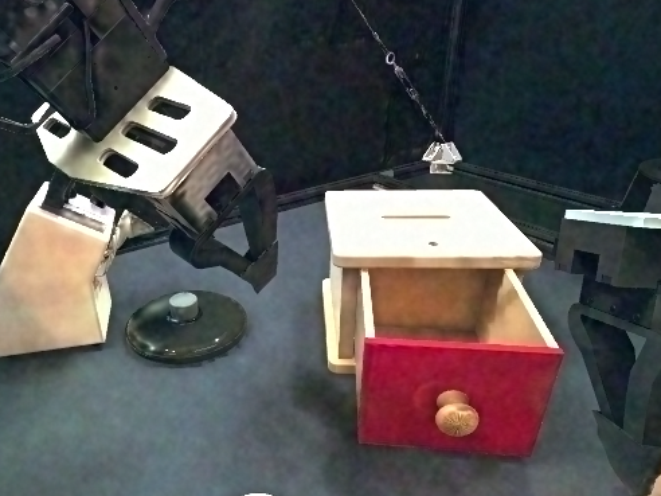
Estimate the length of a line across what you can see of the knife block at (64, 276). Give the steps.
Physical size: about 14.1 cm
Edges: (30, 352), (96, 206)
Size in pixels = sqrt((96 - 30)^2 + (352 - 206)^2) = 160 px
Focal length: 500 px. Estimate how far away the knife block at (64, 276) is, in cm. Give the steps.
Distance from the camera = focal length * physical size / size in pixels = 500 * 14.1 / 160 = 44.1 cm
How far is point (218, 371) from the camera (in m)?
0.42
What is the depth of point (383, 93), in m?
0.81
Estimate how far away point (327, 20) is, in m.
0.70
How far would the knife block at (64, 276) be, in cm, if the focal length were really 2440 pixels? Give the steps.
Distance from the camera = focal length * physical size / size in pixels = 2440 * 14.1 / 160 = 215.0 cm
